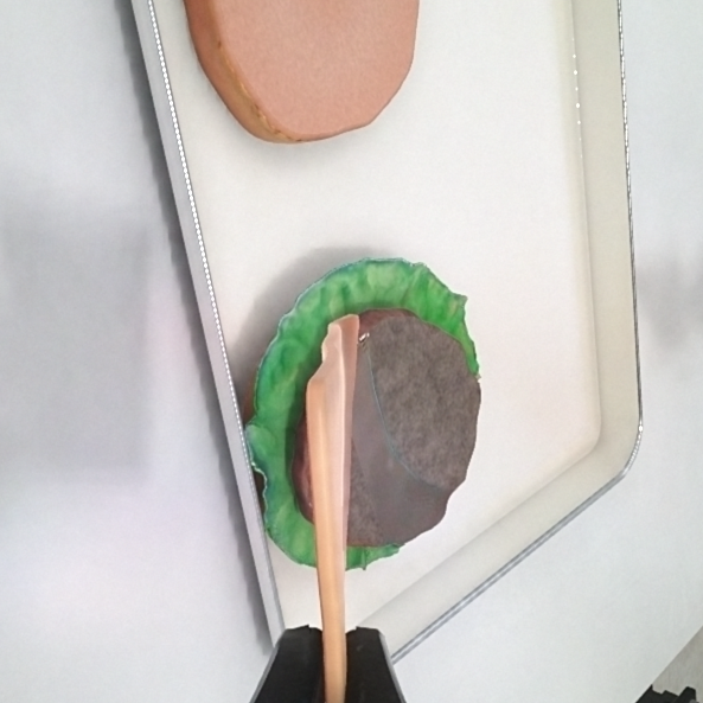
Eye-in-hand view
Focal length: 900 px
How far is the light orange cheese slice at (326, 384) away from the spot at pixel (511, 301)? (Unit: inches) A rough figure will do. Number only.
13

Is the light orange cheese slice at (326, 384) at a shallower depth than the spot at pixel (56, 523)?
Yes

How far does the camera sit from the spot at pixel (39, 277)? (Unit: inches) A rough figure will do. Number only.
10

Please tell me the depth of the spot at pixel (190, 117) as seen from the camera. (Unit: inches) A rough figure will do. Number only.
11

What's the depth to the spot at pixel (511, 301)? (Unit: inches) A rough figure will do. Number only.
17

